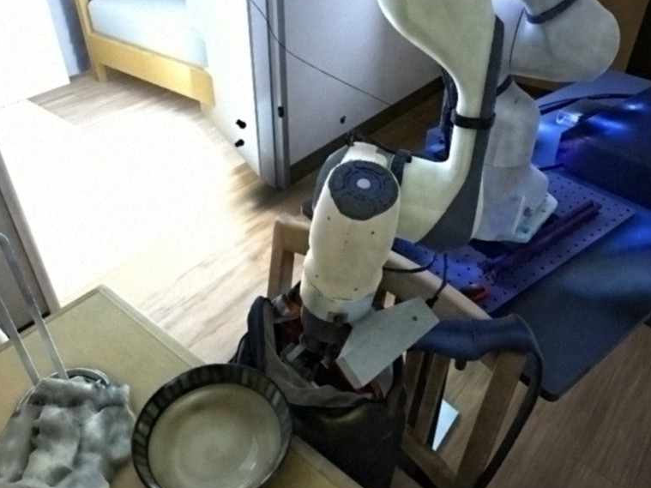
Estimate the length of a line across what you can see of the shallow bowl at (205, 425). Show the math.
Real span ≈ 19.8 cm
Edges: (137, 474), (287, 399)
Span in the image = √((287 − 137)² + (474 − 399)²) = 168 px
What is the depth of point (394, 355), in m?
0.606
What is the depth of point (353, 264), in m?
0.548
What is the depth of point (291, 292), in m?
0.914
